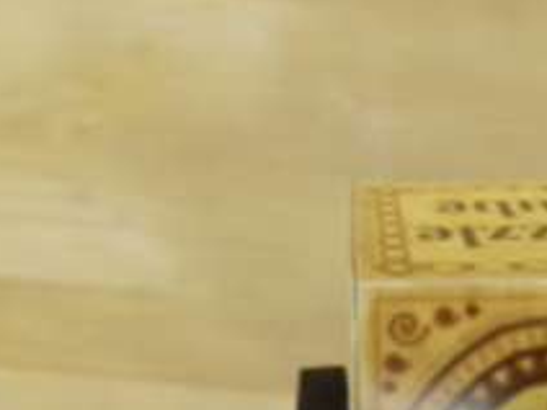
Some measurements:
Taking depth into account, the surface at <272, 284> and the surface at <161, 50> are seven centimetres apart.
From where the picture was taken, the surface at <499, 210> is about eighteen centimetres away.
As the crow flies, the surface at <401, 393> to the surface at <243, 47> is fourteen centimetres.
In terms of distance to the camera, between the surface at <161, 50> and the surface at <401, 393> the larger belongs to the surface at <161, 50>.
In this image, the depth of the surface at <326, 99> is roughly twenty-seven centimetres.
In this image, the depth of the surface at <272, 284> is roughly twenty-eight centimetres.
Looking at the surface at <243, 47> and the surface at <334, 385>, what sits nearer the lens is the surface at <334, 385>.
